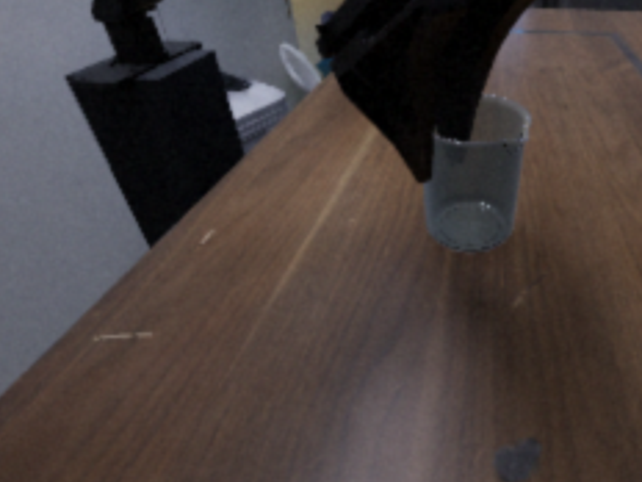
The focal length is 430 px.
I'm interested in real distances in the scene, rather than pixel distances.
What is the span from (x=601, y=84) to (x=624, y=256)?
13.83 inches

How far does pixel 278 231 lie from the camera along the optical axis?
0.360 m

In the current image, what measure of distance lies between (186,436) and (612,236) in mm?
286

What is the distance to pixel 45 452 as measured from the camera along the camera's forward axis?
0.876 ft

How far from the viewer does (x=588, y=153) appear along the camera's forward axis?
361 mm

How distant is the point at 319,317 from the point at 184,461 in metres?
0.089

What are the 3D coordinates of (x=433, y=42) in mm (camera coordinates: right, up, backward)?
(49, 87, -172)

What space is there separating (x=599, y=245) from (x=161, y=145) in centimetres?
66.4

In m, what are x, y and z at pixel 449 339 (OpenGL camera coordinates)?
(0.079, -0.056, -0.252)

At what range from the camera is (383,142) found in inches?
17.36

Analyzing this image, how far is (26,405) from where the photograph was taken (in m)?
0.290

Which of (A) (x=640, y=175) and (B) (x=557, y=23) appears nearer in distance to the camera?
(A) (x=640, y=175)

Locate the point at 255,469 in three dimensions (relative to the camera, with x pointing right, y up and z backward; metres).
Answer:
(-0.020, -0.098, -0.231)

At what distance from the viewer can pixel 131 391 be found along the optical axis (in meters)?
0.281

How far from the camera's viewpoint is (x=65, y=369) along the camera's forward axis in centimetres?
30.3

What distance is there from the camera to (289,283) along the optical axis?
31.5cm

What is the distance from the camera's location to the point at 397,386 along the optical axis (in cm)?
24.0

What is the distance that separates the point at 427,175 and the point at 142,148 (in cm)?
62.9

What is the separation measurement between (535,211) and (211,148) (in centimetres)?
61.4
